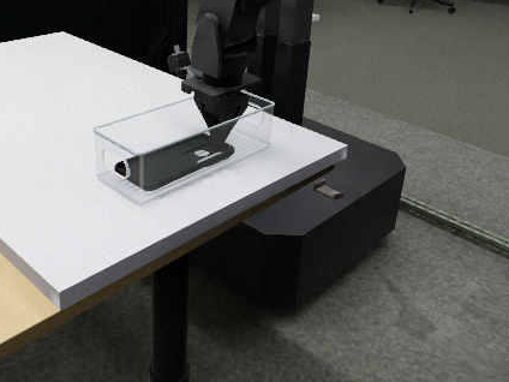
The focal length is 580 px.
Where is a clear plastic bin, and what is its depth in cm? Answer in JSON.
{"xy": [179, 136], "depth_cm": 84.7}
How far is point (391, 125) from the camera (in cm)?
253.9
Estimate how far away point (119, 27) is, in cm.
244.6
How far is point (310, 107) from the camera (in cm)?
268.1
